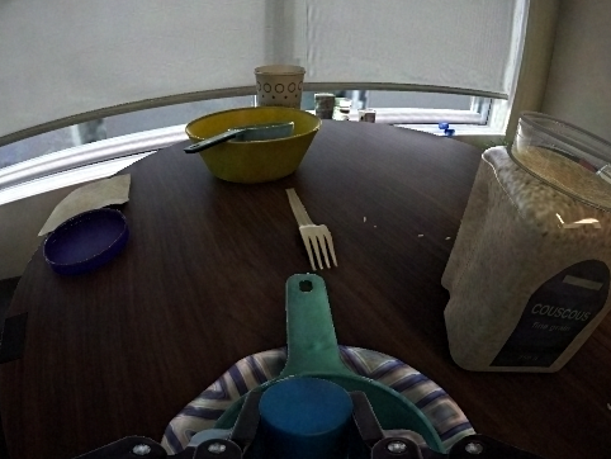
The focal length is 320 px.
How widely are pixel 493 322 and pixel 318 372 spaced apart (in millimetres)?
103

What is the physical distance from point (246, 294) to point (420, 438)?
18.2 cm

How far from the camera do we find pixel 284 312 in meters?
0.225

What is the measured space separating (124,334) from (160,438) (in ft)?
0.280

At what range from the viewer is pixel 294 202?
352 millimetres

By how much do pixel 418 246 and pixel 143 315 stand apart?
0.247 m

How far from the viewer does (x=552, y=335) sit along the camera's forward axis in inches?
5.77

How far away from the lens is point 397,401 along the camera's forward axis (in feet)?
0.374

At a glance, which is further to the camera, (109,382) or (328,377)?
(109,382)

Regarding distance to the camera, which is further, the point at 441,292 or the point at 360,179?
the point at 360,179

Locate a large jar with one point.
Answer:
(550,236)

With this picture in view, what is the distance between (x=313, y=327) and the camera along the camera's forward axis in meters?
0.147

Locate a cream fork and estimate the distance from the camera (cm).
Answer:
(312, 233), 28.4 cm

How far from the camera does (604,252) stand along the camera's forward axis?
0.111 meters

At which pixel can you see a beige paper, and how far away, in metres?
(80, 202), 0.335 metres

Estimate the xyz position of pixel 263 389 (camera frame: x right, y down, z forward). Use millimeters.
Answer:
(-17, 63, 116)

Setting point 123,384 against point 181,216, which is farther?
point 181,216

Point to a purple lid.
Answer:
(100, 239)

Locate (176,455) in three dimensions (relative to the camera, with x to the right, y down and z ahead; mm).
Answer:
(-33, 58, 64)

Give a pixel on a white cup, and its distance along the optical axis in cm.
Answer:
[269,85], 45.6 cm

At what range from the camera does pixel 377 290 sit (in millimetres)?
245

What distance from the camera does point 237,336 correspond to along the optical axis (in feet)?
0.674
